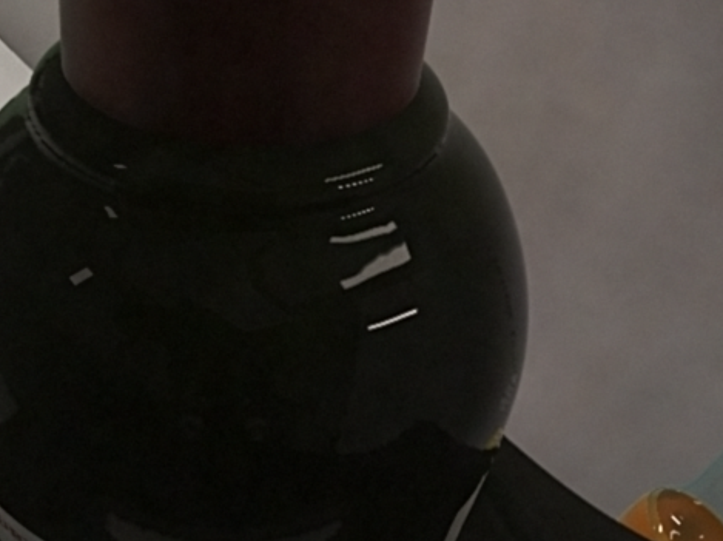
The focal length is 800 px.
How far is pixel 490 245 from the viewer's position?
6.5 cm

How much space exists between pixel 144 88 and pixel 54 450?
0.03 m

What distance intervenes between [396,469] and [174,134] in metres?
0.03

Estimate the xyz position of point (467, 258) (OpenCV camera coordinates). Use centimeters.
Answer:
(0.8, -0.1, 6.2)

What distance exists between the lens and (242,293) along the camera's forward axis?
0.05 meters

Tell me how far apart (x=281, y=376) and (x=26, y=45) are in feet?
1.88

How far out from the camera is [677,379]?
38.8 cm

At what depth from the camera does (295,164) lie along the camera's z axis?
0.05 metres

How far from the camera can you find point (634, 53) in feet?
1.20

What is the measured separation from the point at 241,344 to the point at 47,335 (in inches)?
0.55

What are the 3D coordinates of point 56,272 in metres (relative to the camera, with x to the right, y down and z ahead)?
(-0.021, 0.000, 0.053)

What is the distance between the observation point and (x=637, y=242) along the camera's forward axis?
0.38m

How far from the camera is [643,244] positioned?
1.256 feet

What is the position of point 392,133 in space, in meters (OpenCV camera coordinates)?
(0.002, -0.010, 0.058)

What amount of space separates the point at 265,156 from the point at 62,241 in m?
0.02

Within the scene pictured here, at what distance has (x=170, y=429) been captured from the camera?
5.3 cm

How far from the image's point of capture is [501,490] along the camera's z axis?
0.09 metres
